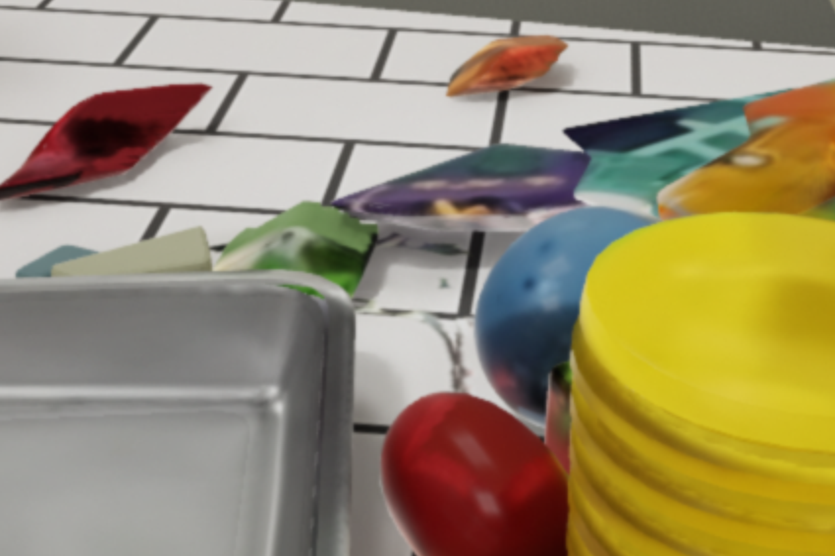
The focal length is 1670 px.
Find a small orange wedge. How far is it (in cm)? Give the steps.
Location: (515, 63)
Edges: (452, 74), (561, 52)
Size in pixels = sqrt((561 - 452)^2 + (74 - 52)^2) = 111 px
True size: about 4.8 cm
Distance from the camera = focal length * true size / size in pixels = 1670 * 4.8 / 111 = 72.2 cm
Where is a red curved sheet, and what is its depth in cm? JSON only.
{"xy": [111, 118], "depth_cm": 63.1}
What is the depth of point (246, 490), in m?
0.439
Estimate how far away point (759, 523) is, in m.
0.315
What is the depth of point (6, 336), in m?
0.472
